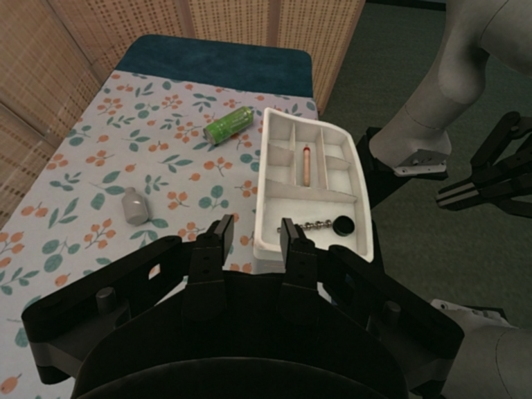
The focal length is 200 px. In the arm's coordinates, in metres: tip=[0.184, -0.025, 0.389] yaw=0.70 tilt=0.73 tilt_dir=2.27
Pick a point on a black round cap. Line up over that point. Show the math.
Black round cap: at (346, 226)
Where the gripper would land: (253, 276)
Offset right in the picture ≈ 0.128 m
Offset up in the picture ≈ 0.054 m
Picture right, in the arm's axes = (cos(yaw), sin(yaw)) = (cos(0.70), sin(0.70)) = (0.765, 0.644)
Picture up, in the arm's axes = (-sin(yaw), cos(yaw)) = (-0.644, 0.765)
Move = offset right × picture right + offset up × picture up = 0.128 × (0.765, 0.644) + 0.054 × (-0.644, 0.765) = (0.063, 0.124) m
New position = tip + move = (0.184, -0.025) + (0.063, 0.124) = (0.247, 0.099) m
Distance to move = √(0.063² + 0.124²) = 0.139 m
Lined up already (within 0.02 m)? 0.139 ≥ 0.02, so no
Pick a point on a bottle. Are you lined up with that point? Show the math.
Bottle: at (136, 201)
Where the gripper would land: (253, 276)
Offset right in the picture ≈ -0.279 m
Offset up in the picture ≈ 0.142 m
Picture right, in the arm's axes = (cos(yaw), sin(yaw)) = (cos(0.70), sin(0.70)) = (0.765, 0.644)
Picture up, in the arm's axes = (-sin(yaw), cos(yaw)) = (-0.644, 0.765)
Move = offset right × picture right + offset up × picture up = -0.279 × (0.765, 0.644) + 0.142 × (-0.644, 0.765) = (-0.305, -0.071) m
New position = tip + move = (0.184, -0.025) + (-0.305, -0.071) = (-0.121, -0.096) m
Distance to move = √((-0.305)² + (-0.071)²) = 0.313 m
Lined up (within 0.02 m)? 0.313 ≥ 0.02, so no
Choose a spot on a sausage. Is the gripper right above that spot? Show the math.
Sausage: at (307, 175)
Where the gripper would land: (253, 276)
Offset right in the picture ≈ 0.072 m
Offset up in the picture ≈ 0.129 m
Picture right, in the arm's axes = (cos(yaw), sin(yaw)) = (cos(0.70), sin(0.70)) = (0.765, 0.644)
Picture up, in the arm's axes = (-sin(yaw), cos(yaw)) = (-0.644, 0.765)
Move = offset right × picture right + offset up × picture up = 0.072 × (0.765, 0.644) + 0.129 × (-0.644, 0.765) = (-0.028, 0.145) m
New position = tip + move = (0.184, -0.025) + (-0.028, 0.145) = (0.156, 0.120) m
Distance to move = √((-0.028)² + 0.145²) = 0.148 m
Lined up (within 0.02 m)? 0.148 ≥ 0.02, so no
